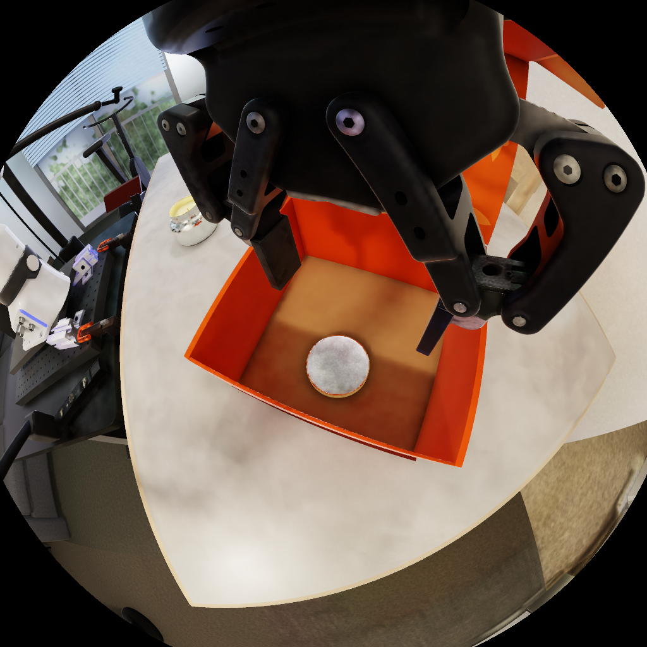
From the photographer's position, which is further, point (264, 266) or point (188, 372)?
point (188, 372)

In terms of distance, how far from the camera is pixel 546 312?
45mm

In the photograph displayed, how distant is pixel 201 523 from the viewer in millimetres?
182

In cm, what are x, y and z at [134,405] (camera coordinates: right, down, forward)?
(-24.9, 10.9, 24.5)

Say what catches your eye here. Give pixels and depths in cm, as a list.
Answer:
- round lid (334, 364): 23.9 cm

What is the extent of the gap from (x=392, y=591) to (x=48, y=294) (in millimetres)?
1461

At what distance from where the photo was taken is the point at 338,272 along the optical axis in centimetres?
30.5

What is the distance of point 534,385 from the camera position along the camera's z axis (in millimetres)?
220

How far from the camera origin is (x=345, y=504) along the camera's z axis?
19.2 centimetres

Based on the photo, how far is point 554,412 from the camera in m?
0.200

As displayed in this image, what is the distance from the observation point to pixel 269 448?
0.222 metres

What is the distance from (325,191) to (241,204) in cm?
3.1

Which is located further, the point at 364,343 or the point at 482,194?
the point at 364,343

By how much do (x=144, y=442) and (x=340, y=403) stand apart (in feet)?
0.820

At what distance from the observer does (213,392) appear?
9.87 inches

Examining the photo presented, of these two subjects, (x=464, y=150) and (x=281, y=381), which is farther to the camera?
(x=281, y=381)

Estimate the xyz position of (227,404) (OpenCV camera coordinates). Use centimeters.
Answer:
(-10.4, 8.8, 24.4)

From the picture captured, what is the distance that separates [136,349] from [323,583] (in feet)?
1.231
